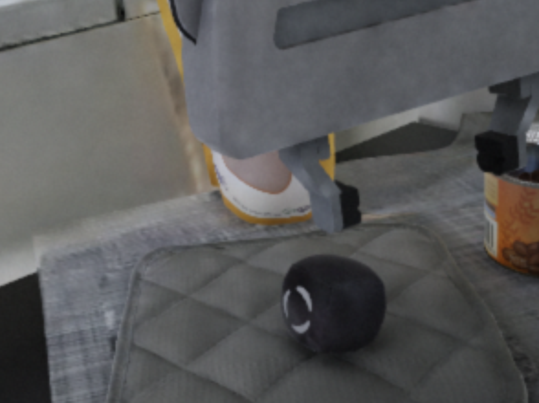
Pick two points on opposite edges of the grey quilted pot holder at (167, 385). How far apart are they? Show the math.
Real span ≈ 21.3 cm
Opposite edges: (108, 389), (483, 301)
Apparent span = √((483 − 108)² + (389 − 301)²) = 385 px
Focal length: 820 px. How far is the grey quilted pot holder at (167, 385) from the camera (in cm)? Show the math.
Depth = focal length × real span / apparent span = 820 × 21.3 / 385 = 45.4 cm
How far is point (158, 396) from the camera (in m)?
0.42
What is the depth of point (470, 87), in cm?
35.2
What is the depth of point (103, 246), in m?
0.61
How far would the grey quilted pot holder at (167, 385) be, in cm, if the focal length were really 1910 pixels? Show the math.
Depth = focal length × real span / apparent span = 1910 × 21.3 / 385 = 105.7 cm
